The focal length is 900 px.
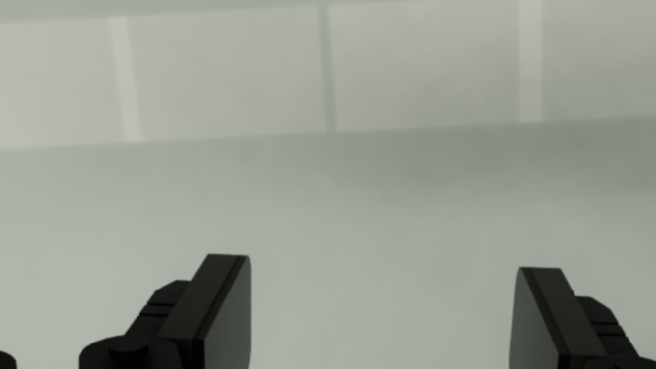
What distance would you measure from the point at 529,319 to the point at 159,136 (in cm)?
11.5

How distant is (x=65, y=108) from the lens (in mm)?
222

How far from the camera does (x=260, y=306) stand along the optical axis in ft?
0.762

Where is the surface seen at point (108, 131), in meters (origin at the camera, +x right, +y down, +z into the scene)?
(-0.053, -0.013, 0.223)

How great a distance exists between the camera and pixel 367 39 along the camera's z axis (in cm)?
21.2

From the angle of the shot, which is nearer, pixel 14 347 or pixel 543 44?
pixel 543 44

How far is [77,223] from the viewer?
23.0 centimetres

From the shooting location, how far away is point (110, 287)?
23.4 centimetres

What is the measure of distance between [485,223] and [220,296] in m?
0.104

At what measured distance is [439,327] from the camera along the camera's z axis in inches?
9.07

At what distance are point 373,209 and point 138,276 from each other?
0.205 feet

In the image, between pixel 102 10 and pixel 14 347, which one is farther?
pixel 14 347

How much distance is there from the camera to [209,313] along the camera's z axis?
0.420 feet

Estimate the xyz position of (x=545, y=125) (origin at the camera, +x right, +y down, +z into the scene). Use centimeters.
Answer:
(5.2, -1.4, 21.5)

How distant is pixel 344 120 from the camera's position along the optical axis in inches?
8.57

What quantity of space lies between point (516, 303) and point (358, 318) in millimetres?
84

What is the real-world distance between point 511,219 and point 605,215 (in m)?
0.023

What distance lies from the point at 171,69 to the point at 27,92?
0.036 meters

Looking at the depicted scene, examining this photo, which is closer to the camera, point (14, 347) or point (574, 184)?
point (574, 184)

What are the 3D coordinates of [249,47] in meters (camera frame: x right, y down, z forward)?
(-0.018, -0.032, 0.215)

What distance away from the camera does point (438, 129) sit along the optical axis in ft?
0.711
